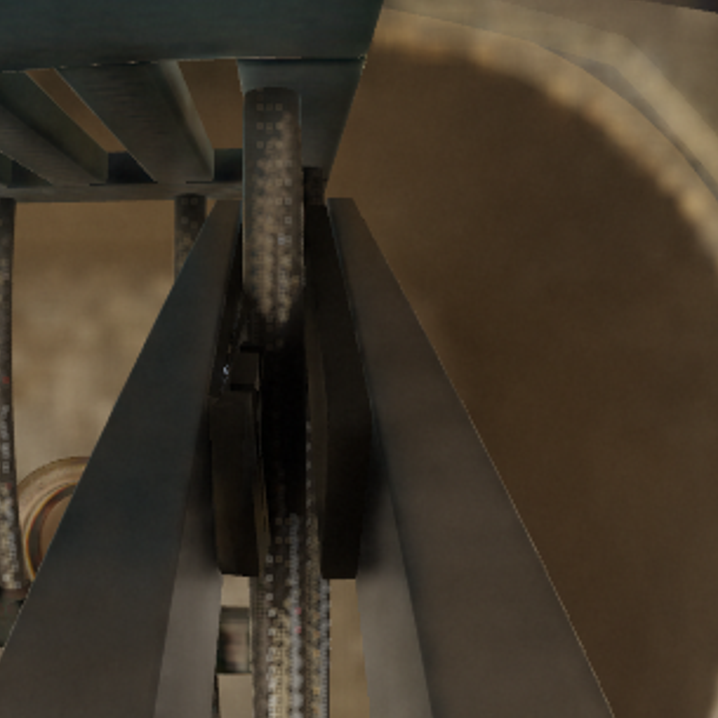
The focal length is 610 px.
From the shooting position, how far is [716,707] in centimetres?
10.4

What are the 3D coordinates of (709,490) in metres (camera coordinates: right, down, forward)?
(0.073, 0.031, 0.114)

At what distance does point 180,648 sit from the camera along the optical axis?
0.096ft

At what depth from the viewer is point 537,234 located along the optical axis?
0.140 m

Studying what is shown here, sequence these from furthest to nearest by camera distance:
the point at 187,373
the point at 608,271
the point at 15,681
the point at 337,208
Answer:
the point at 608,271
the point at 337,208
the point at 187,373
the point at 15,681

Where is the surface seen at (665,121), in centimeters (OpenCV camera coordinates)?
(5.4, -3.8, 9.1)

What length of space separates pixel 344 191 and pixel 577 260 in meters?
0.070

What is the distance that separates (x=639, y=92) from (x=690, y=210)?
0.022 metres

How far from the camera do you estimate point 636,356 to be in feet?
0.436

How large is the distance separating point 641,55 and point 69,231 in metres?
0.196

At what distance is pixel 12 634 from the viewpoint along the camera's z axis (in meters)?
0.024

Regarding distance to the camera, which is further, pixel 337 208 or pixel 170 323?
pixel 337 208

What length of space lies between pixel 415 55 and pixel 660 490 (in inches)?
4.28

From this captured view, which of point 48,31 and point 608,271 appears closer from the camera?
point 48,31

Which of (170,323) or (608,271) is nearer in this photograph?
(170,323)

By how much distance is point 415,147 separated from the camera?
12.9 cm

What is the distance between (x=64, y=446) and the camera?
260mm

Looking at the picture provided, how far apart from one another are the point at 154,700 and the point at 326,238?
0.056 meters

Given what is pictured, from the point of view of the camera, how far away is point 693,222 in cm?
9.5

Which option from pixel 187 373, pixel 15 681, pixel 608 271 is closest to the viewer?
pixel 15 681

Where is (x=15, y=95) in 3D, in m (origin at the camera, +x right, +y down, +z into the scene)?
(-0.037, -0.027, 0.054)

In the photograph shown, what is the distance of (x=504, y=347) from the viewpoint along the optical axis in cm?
20.1

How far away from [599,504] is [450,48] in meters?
0.122
